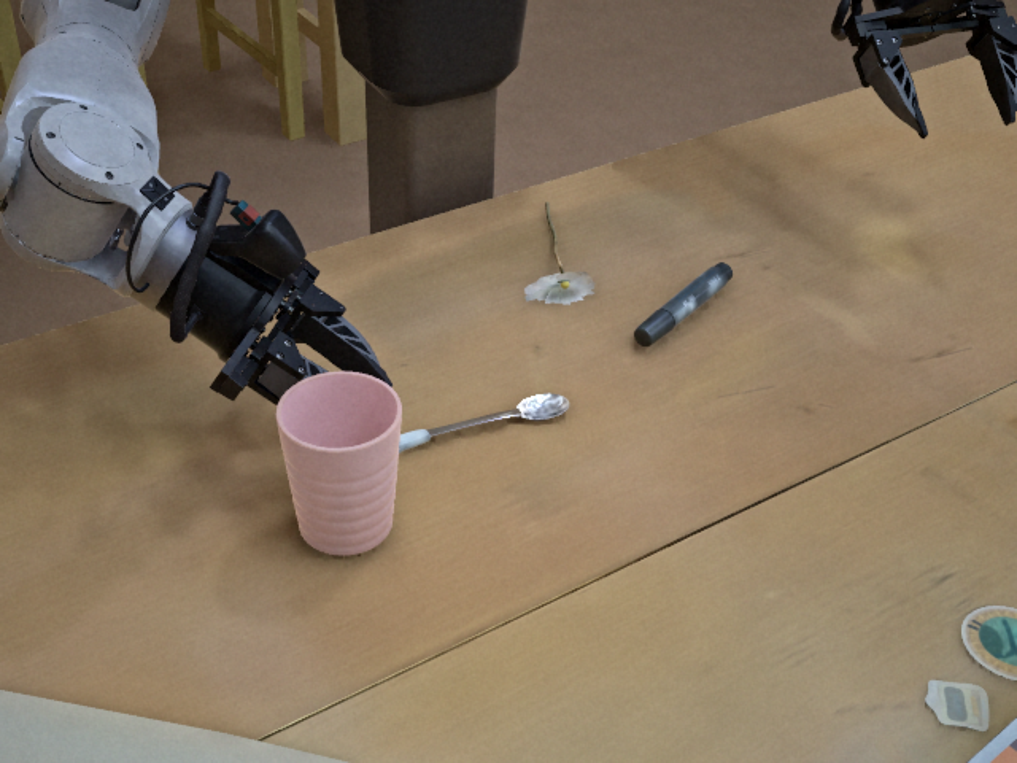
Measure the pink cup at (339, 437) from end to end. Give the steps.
True span ~ 12.2 cm
Edge pixels: (339, 371), (339, 554)
Span in the image = 554 - 371 = 183 px
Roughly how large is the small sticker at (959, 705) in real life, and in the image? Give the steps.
True span ~ 3.8 cm
Edge pixels: (924, 702), (988, 708)
Span in the image = sqrt((988 - 924)**2 + (708 - 702)**2) = 64 px
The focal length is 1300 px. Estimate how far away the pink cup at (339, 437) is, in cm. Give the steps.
Depth = focal length * true span / span in the image = 1300 * 12.2 / 183 = 86.7 cm
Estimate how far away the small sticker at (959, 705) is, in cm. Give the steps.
Depth = focal length * true span / span in the image = 1300 * 3.8 / 64 = 77.2 cm
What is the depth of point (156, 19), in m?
1.10
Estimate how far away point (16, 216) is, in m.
0.88
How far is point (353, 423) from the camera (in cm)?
88.6
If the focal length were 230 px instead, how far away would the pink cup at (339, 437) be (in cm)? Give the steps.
Depth = focal length * true span / span in the image = 230 * 12.2 / 183 = 15.3 cm
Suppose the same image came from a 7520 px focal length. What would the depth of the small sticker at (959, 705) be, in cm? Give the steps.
Depth = focal length * true span / span in the image = 7520 * 3.8 / 64 = 446.5 cm
